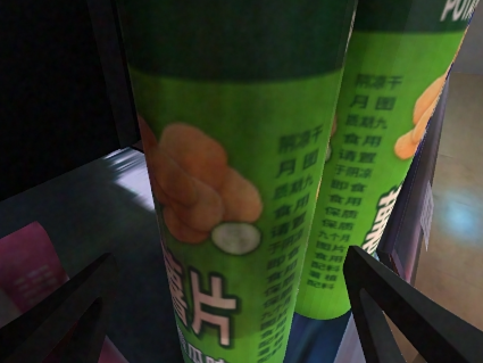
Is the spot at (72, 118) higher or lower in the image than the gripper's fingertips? higher
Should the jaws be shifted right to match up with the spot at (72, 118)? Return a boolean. false
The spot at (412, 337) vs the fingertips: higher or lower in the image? lower
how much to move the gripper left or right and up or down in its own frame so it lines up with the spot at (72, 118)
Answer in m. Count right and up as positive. [-0.20, -0.04]
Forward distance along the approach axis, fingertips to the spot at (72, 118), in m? 0.25
